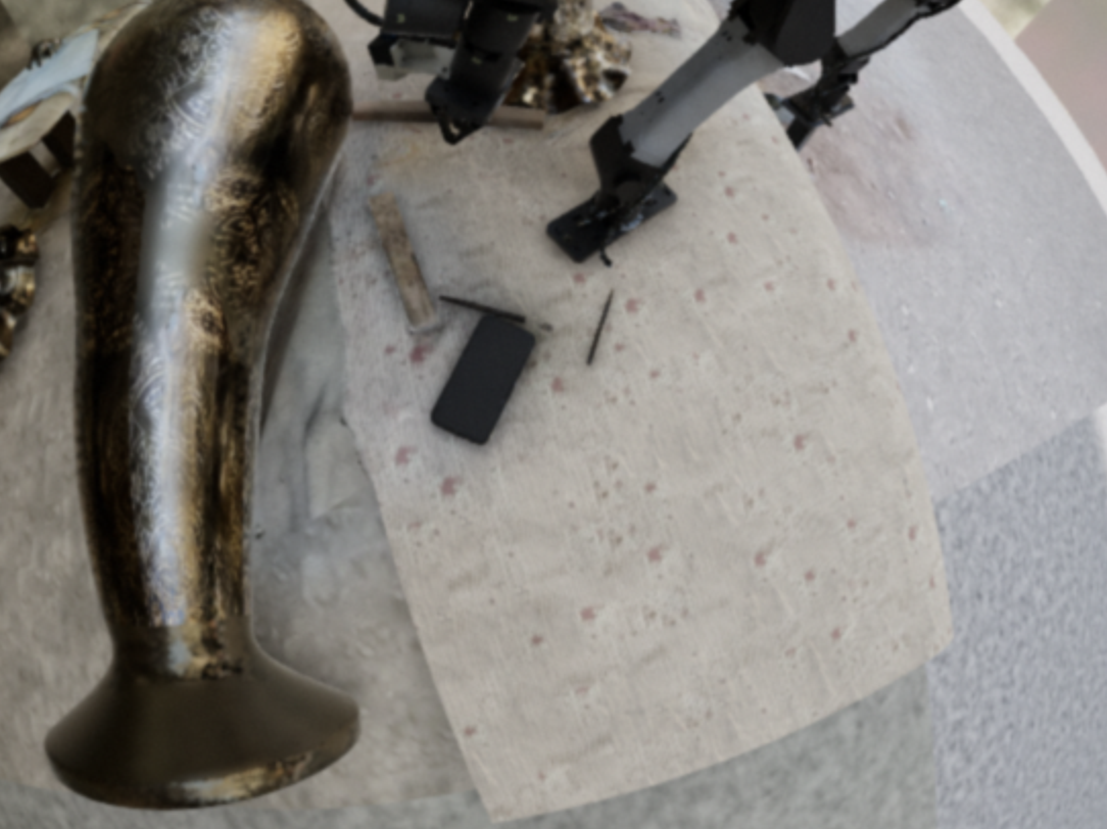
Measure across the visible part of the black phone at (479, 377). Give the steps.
True span: about 7.4 cm
Edge pixels: (455, 365), (512, 394)
Span in the image = sqrt((512 - 455)^2 + (394 - 365)^2) = 64 px
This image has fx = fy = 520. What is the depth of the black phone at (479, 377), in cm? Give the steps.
Distance = focal length * true span / span in the image = 520 * 7.4 / 64 = 60.1 cm
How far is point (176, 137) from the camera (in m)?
0.32
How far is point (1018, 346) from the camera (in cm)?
138.6
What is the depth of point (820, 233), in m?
0.76
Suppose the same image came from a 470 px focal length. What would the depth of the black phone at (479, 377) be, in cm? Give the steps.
Distance = focal length * true span / span in the image = 470 * 7.4 / 64 = 54.3 cm
